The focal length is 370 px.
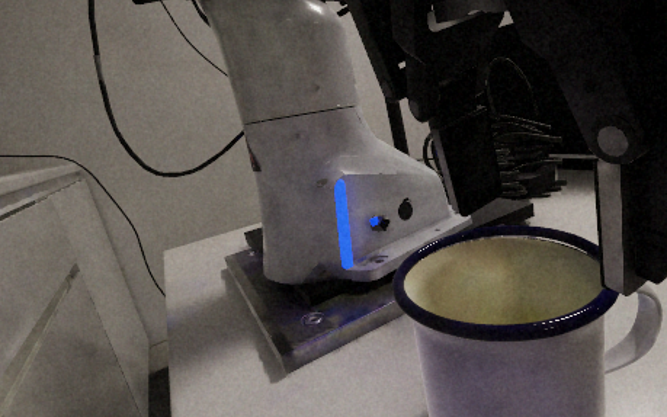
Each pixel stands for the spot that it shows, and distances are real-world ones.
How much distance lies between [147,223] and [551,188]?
5.114 feet

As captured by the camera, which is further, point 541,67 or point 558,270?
point 541,67

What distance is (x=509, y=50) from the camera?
60.7cm

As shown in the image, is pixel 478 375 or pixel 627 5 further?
pixel 478 375

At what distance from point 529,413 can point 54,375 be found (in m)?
0.771

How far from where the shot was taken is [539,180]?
0.471 metres

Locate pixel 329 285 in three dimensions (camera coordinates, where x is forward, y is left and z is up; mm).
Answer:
(314, -1, -63)

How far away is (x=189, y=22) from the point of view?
1603 millimetres

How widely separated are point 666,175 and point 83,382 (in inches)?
37.78

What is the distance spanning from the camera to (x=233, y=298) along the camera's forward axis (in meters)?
0.392

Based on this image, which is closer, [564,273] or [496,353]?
[496,353]

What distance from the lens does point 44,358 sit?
0.666m

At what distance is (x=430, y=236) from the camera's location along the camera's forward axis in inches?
13.64

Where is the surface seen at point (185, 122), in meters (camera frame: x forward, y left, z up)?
(1.649, 0.574, 0.355)

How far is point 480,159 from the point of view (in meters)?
0.129

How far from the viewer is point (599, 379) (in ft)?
0.408

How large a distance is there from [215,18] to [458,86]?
0.260 meters
